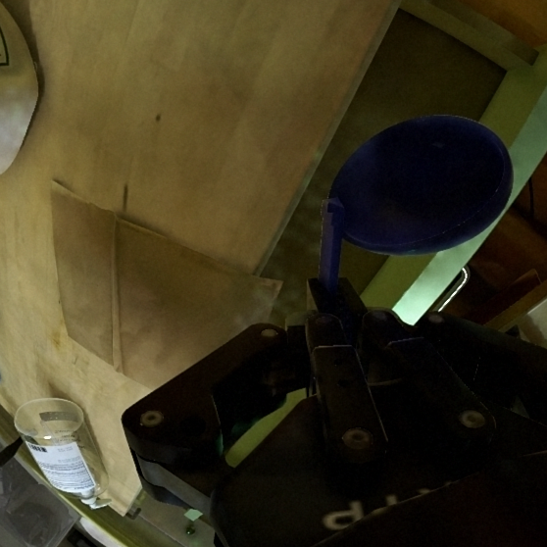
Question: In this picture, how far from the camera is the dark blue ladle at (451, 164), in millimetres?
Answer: 148 mm

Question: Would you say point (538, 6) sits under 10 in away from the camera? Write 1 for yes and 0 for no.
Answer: 0

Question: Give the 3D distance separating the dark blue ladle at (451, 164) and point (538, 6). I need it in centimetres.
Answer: 99.2 cm

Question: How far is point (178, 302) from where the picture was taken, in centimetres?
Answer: 27.2 cm

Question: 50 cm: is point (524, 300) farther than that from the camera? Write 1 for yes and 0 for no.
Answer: 0

